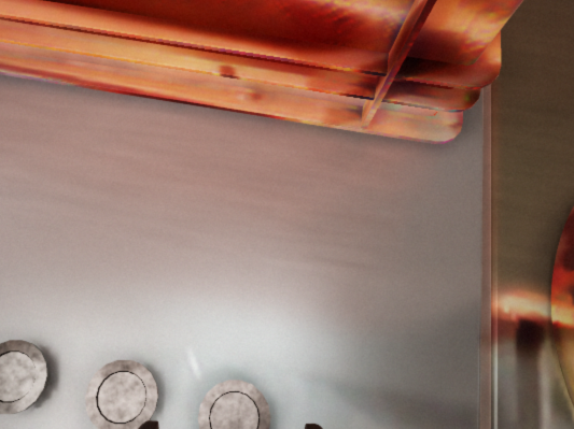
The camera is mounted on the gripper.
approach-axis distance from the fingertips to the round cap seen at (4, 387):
0.051 m.
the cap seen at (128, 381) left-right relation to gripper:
Left.
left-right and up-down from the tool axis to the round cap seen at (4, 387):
0.076 m to the left / 0.022 m down.
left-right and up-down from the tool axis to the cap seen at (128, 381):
0.034 m to the left / 0.021 m down.
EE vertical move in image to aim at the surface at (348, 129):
Up.
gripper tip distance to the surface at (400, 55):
0.126 m.
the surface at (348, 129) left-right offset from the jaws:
0.049 m to the right.
